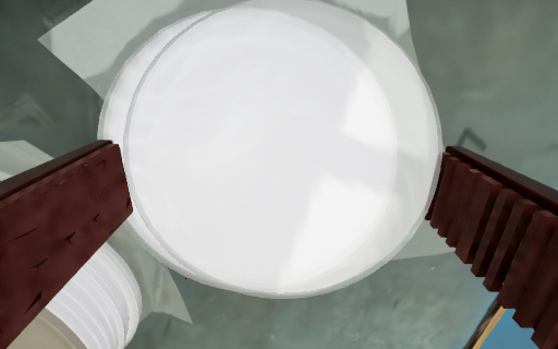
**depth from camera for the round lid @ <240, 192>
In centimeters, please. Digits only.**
7.6

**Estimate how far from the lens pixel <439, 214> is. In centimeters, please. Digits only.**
7.4

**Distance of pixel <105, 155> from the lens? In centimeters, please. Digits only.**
6.8

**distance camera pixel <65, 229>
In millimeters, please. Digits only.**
55

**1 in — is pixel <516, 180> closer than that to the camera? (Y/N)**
N

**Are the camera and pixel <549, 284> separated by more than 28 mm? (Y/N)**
Y

